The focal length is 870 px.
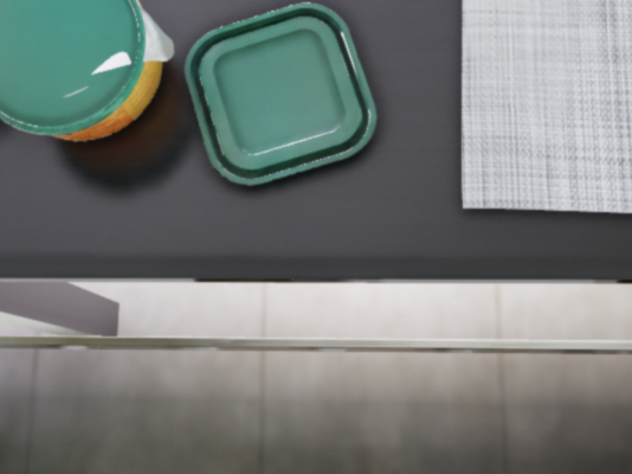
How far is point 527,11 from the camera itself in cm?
46.1

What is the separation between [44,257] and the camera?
451 mm

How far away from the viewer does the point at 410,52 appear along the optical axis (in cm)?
46.2

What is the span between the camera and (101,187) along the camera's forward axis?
45.7 centimetres

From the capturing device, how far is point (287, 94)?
1.494ft

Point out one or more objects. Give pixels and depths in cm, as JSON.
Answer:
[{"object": "round green lid", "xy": [25, 18], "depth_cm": 40.3}]

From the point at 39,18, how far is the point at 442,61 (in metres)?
0.207

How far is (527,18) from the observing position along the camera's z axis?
1.509 ft

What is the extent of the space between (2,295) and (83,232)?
39.1 cm

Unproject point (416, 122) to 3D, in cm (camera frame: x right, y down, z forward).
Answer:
(5.2, -6.0, 45.4)

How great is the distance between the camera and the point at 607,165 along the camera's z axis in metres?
0.444

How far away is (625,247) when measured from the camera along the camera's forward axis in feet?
1.436

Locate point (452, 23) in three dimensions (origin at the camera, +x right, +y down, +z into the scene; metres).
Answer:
(0.074, -0.115, 0.463)

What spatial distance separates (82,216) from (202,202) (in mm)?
65

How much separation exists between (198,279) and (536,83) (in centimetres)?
20.3
